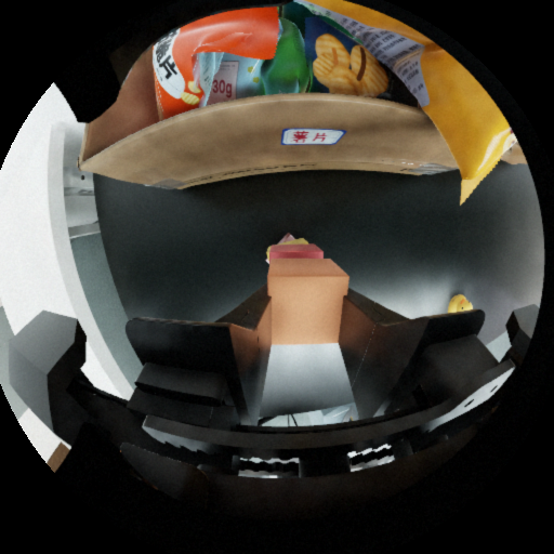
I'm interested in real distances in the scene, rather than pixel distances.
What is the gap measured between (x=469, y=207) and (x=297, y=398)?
1.390 feet

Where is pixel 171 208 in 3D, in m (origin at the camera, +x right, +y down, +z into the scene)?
(-0.128, -0.083, 0.216)

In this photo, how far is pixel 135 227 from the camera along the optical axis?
0.22 metres

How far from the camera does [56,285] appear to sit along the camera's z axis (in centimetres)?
17.4

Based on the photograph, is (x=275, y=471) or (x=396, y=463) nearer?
(x=396, y=463)

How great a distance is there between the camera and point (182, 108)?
9.1 centimetres

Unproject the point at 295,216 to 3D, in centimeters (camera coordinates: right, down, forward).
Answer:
(2.1, -6.7, 22.0)

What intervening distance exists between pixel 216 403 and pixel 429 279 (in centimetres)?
31.0

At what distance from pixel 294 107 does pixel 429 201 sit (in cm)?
24.2

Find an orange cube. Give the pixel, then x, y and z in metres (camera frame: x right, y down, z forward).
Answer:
(315, 291), at (0.016, 0.006, 0.086)

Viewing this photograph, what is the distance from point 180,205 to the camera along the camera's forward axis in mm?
215

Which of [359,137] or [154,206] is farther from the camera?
[154,206]

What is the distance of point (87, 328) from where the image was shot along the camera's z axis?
0.673 ft

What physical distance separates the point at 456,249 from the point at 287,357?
30.6 centimetres

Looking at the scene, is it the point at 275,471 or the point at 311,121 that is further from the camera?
the point at 311,121

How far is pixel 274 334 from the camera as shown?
0.09 metres

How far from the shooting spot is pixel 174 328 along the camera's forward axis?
0.04m

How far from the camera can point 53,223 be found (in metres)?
0.15
